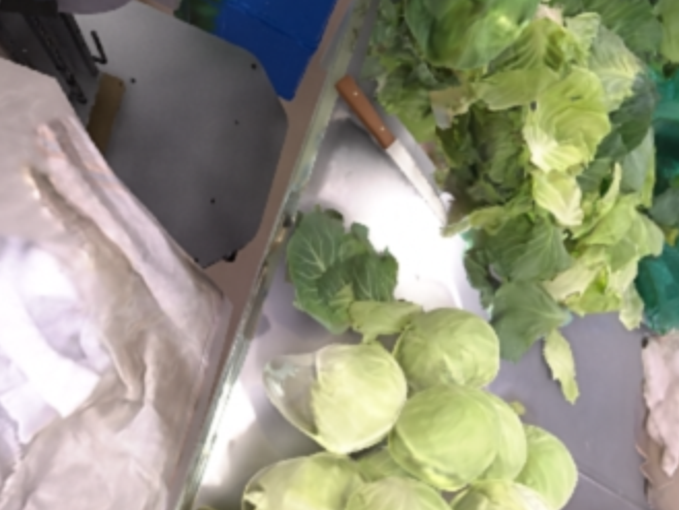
At what distance from the camera does the white rag located at column 655, row 426 appear?
It's about 0.713 m away.
The surface at column 498, row 153 is further than the surface at column 62, row 135 by how much?
Roughly 0.074 m.
Tell me the distance from the viewpoint to the surface at column 568, row 83.
0.532 m from the camera.
Which is further off, the surface at column 490, row 453 or the surface at column 182, row 358?
Looks like the surface at column 182, row 358.
Estimate the distance that separates the white rag located at column 655, row 426 and the surface at column 312, row 424.
0.670 m
What's the depth of the surface at column 428, row 413 in this frame?
Approximately 0.411 m.
